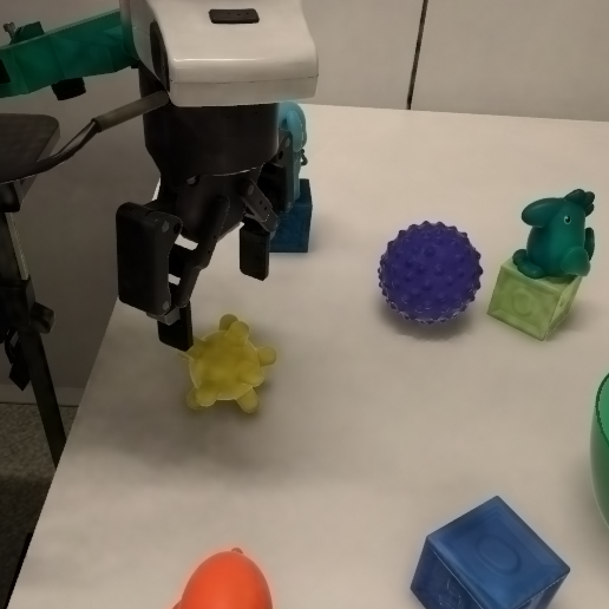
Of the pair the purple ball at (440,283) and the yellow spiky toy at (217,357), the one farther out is the purple ball.
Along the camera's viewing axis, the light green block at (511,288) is 57.5 cm out.
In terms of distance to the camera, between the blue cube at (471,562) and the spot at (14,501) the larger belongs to the spot at (14,501).
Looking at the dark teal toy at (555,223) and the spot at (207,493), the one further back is the dark teal toy at (555,223).
